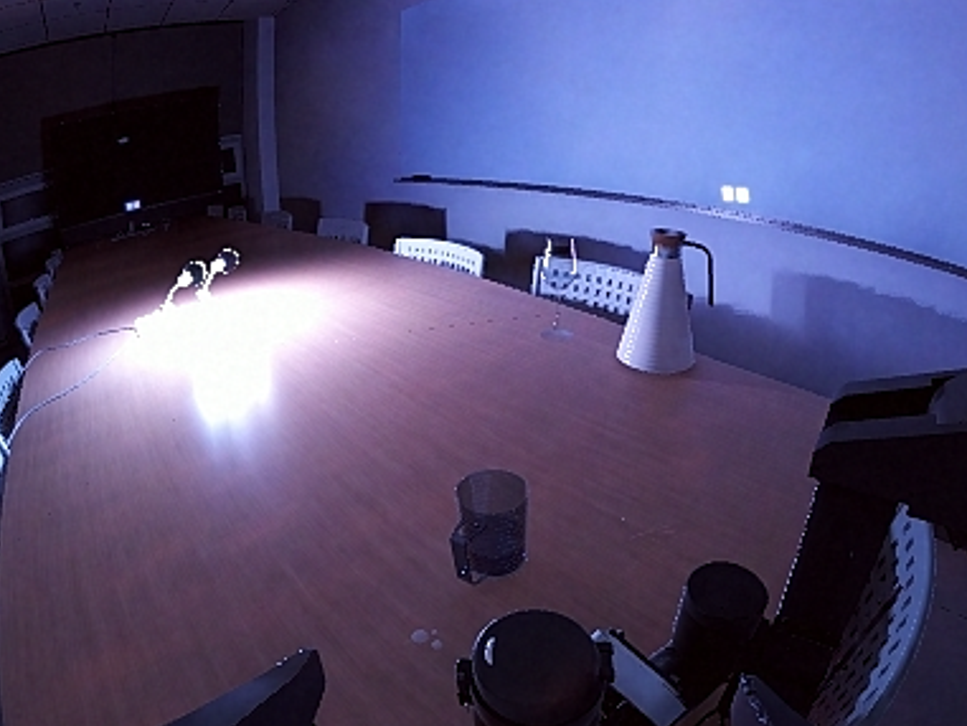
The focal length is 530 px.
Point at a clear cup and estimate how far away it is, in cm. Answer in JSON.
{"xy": [496, 547], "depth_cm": 51.4}
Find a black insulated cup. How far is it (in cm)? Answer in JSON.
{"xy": [541, 679], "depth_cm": 19.9}
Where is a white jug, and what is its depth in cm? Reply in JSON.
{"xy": [653, 316], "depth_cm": 100.0}
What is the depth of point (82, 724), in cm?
28.6
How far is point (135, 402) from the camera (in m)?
0.850
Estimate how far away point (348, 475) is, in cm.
69.4
